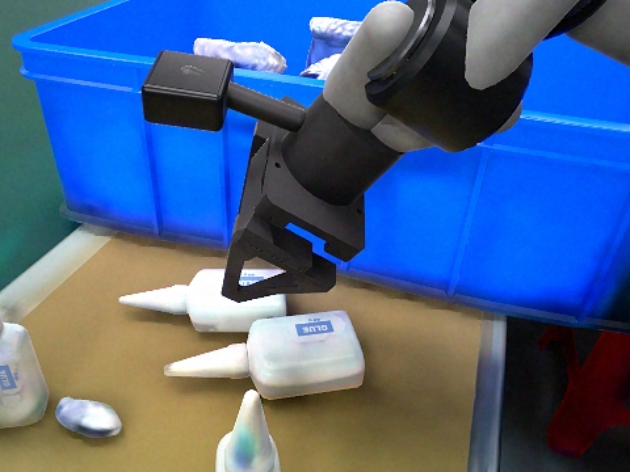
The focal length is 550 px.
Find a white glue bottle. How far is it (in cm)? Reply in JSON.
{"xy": [318, 355], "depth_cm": 38.8}
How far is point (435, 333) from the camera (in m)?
0.46
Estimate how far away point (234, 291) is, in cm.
35.3
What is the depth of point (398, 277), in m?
0.49
